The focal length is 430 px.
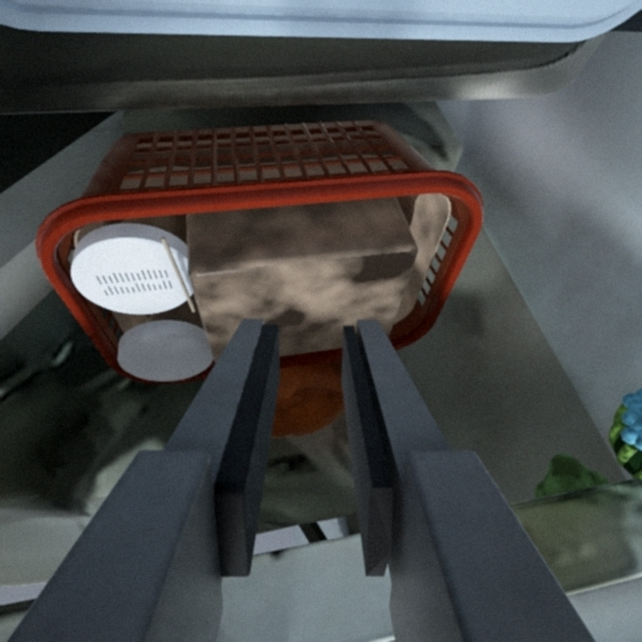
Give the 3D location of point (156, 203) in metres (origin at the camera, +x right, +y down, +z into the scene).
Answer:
(-0.064, -0.046, 0.169)

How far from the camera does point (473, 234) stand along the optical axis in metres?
0.218

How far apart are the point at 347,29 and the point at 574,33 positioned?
9.6 cm

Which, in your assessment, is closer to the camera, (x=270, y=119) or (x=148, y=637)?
(x=148, y=637)

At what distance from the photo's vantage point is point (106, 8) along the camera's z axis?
13.6cm

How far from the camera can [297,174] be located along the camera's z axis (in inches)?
8.18

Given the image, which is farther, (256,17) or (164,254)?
(164,254)

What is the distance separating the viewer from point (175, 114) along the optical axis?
0.254 metres

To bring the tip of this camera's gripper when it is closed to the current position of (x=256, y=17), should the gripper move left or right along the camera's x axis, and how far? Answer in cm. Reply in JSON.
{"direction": "left", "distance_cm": 2.0}

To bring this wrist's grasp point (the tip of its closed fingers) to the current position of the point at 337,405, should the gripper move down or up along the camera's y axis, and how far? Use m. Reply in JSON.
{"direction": "down", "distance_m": 0.055}

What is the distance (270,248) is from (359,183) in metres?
0.047

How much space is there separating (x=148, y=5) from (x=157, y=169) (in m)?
0.083

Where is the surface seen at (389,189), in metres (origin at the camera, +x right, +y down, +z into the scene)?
(0.029, -0.056, 0.184)

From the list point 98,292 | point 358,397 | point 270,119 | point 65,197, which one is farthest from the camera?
point 270,119

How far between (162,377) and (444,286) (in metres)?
0.176

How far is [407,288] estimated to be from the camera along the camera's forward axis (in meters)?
0.290

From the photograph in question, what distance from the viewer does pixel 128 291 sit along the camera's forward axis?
0.202 m

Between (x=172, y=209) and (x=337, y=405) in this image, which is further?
(x=337, y=405)

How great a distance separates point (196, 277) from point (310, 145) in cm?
9.6

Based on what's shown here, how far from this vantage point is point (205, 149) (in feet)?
0.727

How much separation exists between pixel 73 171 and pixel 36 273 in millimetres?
64

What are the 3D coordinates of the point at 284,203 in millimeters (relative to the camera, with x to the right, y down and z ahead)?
(-15, -49, 179)

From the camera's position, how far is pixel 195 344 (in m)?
0.236

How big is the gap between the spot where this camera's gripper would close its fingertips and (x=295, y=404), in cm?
21.9

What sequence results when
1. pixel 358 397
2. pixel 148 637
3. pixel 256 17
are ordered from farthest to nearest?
pixel 256 17
pixel 358 397
pixel 148 637

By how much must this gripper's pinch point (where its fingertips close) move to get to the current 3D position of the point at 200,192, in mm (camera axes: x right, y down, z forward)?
(-46, -58, 87)

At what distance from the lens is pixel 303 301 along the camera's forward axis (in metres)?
0.211
